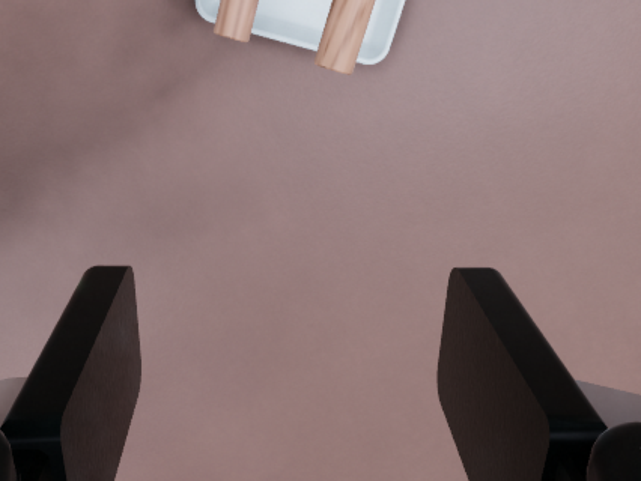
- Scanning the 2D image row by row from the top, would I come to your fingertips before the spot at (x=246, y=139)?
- no
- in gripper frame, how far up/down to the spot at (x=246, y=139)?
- 0.039 m down
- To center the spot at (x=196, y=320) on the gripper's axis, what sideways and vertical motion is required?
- 0.043 m to the left; 0.159 m down
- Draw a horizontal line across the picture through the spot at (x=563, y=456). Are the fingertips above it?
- yes
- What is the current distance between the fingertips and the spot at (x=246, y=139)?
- 0.276 m
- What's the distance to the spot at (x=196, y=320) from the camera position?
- 0.409 m
